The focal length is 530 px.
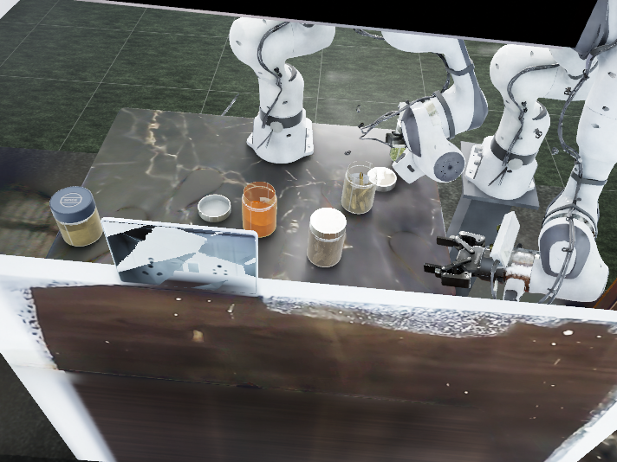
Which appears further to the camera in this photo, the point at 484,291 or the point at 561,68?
the point at 484,291

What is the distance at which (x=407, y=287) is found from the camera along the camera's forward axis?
1.175 m

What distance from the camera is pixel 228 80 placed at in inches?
117.67

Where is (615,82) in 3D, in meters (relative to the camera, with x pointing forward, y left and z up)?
(0.812, -0.476, 0.230)

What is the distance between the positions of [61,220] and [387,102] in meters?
2.128

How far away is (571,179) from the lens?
102.8 centimetres

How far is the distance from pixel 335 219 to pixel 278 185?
0.284m

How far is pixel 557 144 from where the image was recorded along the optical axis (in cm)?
270.0

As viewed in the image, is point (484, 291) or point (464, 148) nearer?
point (464, 148)

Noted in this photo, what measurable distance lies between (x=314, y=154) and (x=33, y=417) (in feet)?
3.925

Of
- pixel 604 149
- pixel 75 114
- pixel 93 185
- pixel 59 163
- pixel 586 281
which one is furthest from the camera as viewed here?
pixel 75 114

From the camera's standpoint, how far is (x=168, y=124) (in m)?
1.517

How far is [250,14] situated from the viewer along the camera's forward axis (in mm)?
530

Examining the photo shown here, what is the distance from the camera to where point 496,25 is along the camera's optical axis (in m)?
0.518

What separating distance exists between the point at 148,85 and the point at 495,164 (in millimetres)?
2181

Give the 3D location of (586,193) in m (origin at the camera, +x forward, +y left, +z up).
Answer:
(1.024, -0.543, 0.074)

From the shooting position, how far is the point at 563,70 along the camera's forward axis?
112.9 cm

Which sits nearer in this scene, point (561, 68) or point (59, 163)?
point (561, 68)

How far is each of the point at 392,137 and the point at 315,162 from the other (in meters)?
0.236

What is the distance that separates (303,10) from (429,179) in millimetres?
967

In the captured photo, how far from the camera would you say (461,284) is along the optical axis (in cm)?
109.2

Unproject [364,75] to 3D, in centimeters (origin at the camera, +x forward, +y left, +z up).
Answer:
(307.9, -32.7, 90.8)

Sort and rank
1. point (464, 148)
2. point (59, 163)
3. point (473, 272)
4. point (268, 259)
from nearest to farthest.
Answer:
1. point (473, 272)
2. point (268, 259)
3. point (464, 148)
4. point (59, 163)
